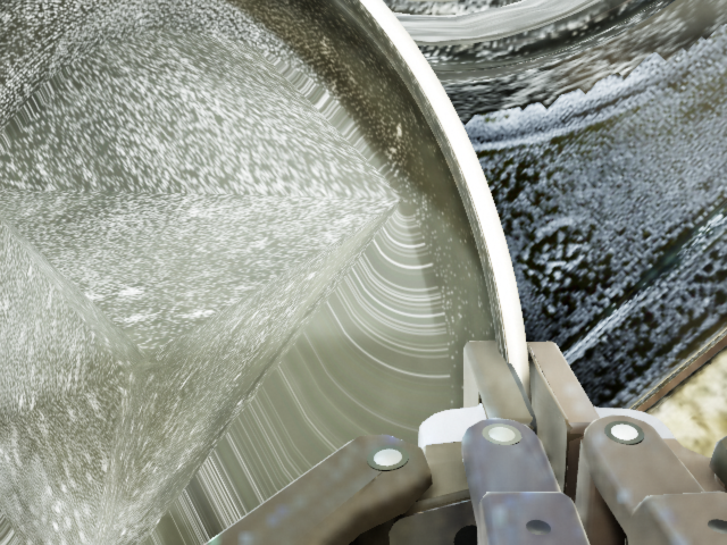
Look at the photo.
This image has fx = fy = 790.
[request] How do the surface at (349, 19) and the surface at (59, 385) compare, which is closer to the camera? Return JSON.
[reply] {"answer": "surface at (349, 19)"}
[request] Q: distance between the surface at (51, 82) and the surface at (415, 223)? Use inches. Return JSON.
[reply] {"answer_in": 5.7}
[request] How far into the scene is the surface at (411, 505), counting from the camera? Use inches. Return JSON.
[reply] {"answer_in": 4.5}
